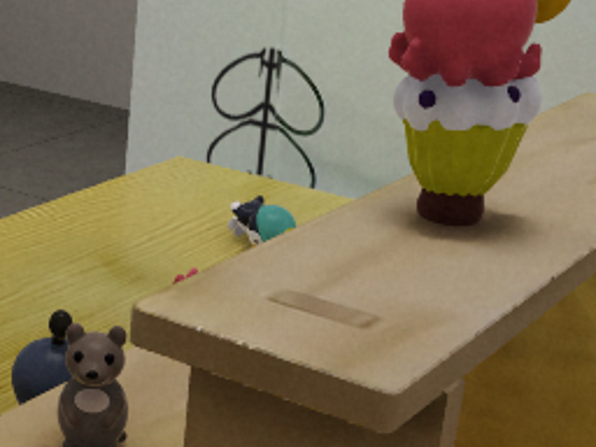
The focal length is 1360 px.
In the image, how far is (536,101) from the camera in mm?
345

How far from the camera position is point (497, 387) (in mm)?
537

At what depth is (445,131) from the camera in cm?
34.1

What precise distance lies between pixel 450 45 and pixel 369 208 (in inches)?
2.04

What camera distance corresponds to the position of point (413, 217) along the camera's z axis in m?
0.36

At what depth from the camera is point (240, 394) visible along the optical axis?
0.30 meters

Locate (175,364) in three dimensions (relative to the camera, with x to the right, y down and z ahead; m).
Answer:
(-0.036, 0.042, 0.402)

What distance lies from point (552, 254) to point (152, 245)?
0.49 meters

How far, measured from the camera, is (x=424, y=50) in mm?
336

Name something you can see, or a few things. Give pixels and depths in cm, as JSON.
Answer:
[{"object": "grey figurine", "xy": [87, 417], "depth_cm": 33.5}]

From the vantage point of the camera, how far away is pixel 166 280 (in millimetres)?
760

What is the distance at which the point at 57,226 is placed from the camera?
0.83 m

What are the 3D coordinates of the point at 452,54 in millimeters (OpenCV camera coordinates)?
(36, -40, 333)
